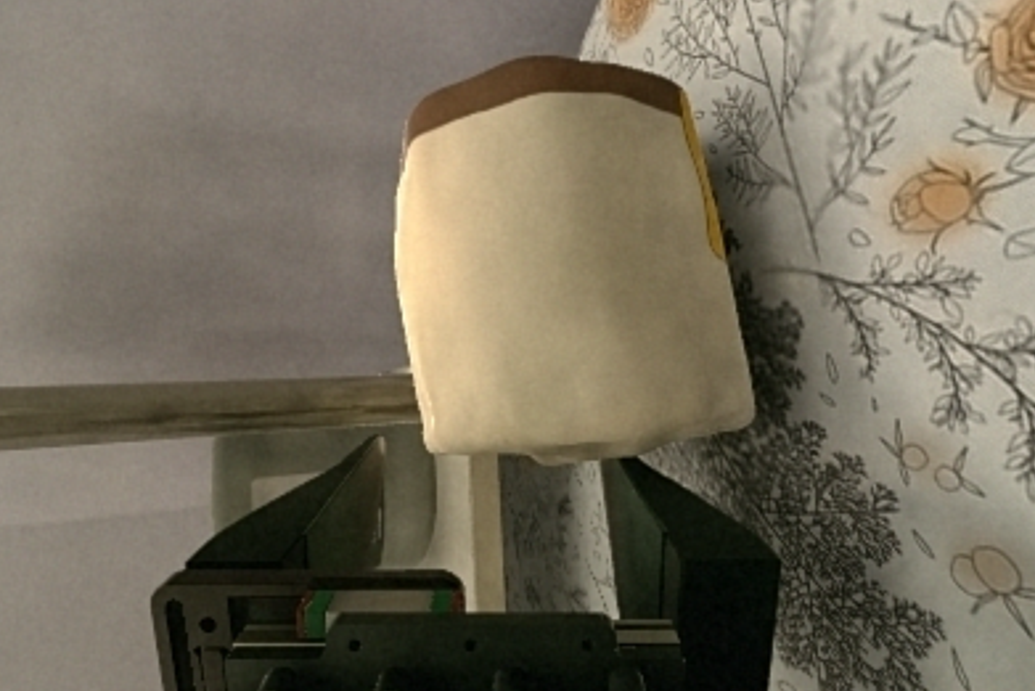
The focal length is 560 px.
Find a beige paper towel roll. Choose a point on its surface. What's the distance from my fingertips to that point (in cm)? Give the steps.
Where the fingertips would meet: at (492, 477), depth ≈ 19.4 cm
Beige paper towel roll: at (578, 176), depth ≈ 15.4 cm
Ahead = object depth - fingertip depth = 15.4 - 19.4 = -4.0 cm
Right of the fingertips ≈ 2.5 cm
Down from the fingertips ≈ -9.0 cm
Distance = √(ahead² + right² + down²) = √((-4.0)² + 2.5² + (-9.0)²) = 10.2 cm
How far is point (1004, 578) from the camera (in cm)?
13.5
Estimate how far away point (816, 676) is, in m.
0.181
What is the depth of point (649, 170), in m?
0.162
